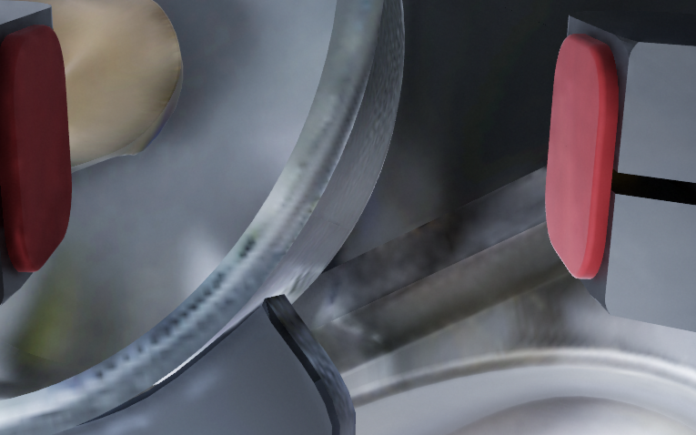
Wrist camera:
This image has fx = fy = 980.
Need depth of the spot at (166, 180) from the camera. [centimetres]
Approximately 26.5 cm.
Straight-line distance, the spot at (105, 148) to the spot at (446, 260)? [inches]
Close to 3.5 in.
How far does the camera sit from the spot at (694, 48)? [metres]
Close to 0.123 m.
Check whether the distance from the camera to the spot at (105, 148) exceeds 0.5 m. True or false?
false
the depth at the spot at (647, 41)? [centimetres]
12.7 cm.
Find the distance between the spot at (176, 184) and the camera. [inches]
Estimated at 10.4 in.
